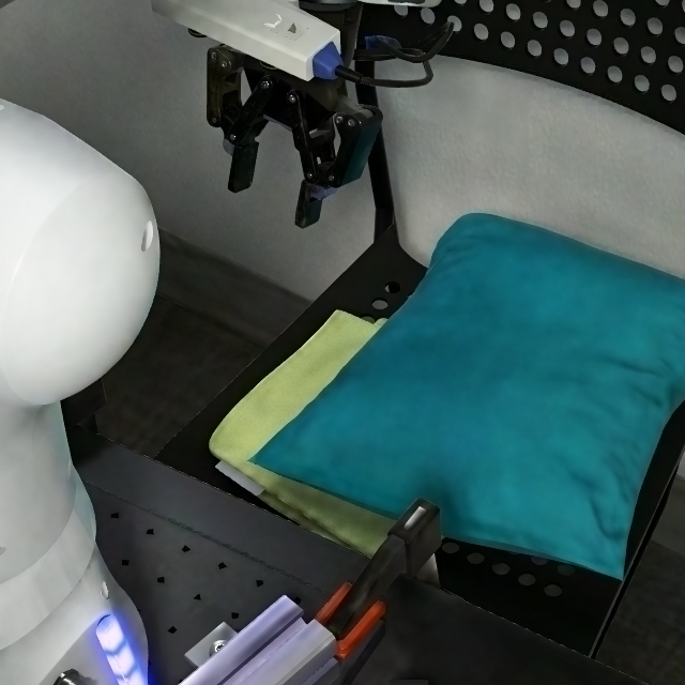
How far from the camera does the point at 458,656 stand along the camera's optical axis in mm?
1092

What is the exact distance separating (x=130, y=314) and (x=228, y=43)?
1.934ft

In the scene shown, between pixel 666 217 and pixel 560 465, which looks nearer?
pixel 560 465

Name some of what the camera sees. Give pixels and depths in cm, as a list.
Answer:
- teal cushion (451, 406): 146.4 cm

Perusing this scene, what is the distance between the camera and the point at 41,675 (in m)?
0.93

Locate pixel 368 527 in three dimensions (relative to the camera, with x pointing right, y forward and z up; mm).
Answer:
(20, 1494, -139)

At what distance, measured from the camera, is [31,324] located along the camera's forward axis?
2.322ft

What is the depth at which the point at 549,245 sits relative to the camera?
1.58 metres

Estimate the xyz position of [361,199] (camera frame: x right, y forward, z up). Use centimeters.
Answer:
(1.9, 197.6, 14.2)

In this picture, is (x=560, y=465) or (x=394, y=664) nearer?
(x=394, y=664)

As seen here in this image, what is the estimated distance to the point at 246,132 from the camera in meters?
1.43

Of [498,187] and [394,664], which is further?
[498,187]

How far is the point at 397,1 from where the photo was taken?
1341 millimetres

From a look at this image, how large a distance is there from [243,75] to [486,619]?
963 mm

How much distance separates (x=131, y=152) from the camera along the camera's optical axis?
2.17 m

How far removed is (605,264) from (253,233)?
2.093 feet

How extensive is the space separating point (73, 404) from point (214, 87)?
32.4 centimetres

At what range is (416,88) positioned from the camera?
1817mm
